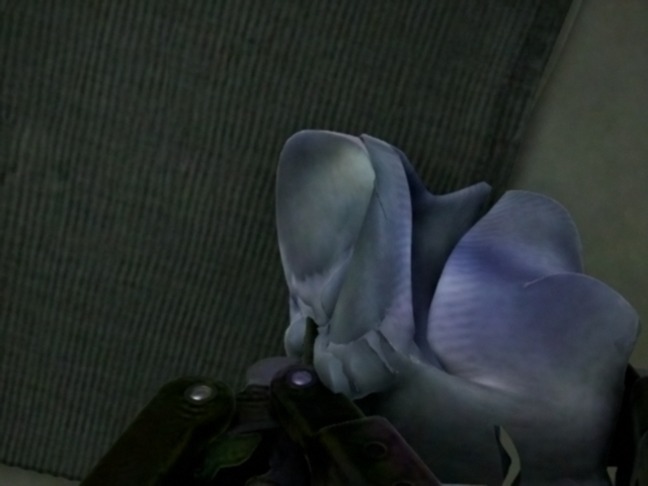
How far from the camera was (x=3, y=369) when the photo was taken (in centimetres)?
23.8

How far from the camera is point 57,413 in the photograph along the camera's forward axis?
0.799 feet

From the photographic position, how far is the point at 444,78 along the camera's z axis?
205 mm

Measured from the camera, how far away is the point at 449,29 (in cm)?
20.0

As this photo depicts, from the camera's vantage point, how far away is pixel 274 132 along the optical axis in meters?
0.21

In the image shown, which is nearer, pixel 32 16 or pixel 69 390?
pixel 32 16

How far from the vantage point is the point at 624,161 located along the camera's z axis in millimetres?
216

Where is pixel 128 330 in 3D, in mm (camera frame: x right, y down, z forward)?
(-73, 33, 233)

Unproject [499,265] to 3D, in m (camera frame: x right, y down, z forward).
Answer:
(0.040, 0.005, 0.143)

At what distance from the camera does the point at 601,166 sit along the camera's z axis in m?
0.22

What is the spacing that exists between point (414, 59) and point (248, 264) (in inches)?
3.59

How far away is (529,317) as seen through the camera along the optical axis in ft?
0.42

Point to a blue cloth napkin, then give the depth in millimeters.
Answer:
(386, 249), 138 millimeters

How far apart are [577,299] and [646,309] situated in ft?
0.43

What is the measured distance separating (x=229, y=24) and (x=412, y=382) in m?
0.14

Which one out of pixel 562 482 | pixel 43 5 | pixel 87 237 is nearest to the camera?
pixel 562 482

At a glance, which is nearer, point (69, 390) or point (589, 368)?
point (589, 368)

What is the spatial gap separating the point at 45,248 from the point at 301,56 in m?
0.11
